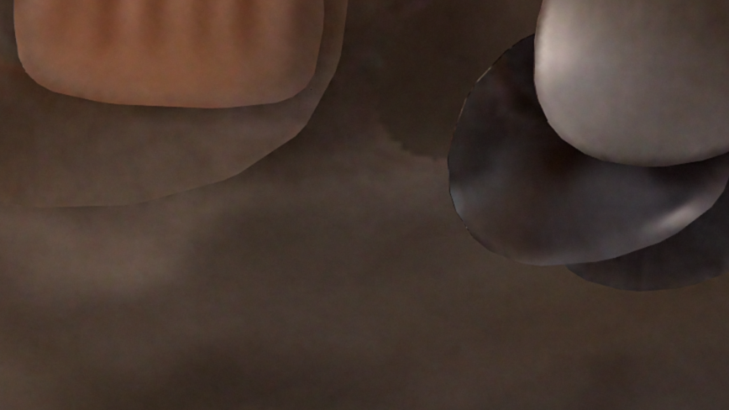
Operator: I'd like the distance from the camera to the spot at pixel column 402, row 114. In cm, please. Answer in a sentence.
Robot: I'd estimate 78.9 centimeters.
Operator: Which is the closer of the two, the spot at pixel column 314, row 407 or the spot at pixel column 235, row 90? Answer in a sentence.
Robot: Pretty sure it's the spot at pixel column 235, row 90.
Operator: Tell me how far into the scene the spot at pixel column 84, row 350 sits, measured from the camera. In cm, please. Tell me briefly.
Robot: 88.5 centimeters.
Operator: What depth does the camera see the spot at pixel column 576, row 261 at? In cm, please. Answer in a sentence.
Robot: The spot at pixel column 576, row 261 sits about 69.0 centimeters away.
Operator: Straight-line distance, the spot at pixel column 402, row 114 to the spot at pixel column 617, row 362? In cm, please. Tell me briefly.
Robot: Around 12.8 centimeters, point to point.
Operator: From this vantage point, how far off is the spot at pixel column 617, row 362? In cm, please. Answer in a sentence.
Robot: It's roughly 84.2 centimeters from the lens.
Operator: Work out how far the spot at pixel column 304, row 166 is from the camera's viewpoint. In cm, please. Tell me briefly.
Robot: About 81.1 centimeters from the camera.
